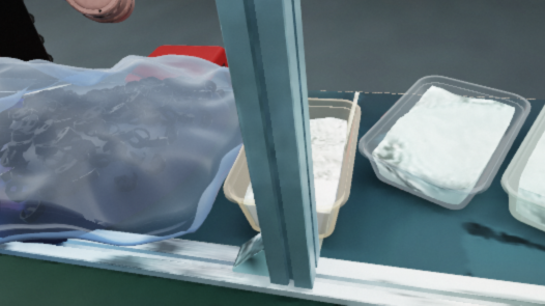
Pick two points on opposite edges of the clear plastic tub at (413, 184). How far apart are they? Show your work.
Actual size ~ 15.1 cm
Opposite edges: (392, 106), (500, 165)
Size in the image = sqrt((500 - 392)**2 + (165 - 106)**2) = 123 px
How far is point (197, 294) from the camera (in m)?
0.404
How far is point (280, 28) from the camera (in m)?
0.241
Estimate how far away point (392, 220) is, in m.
0.451
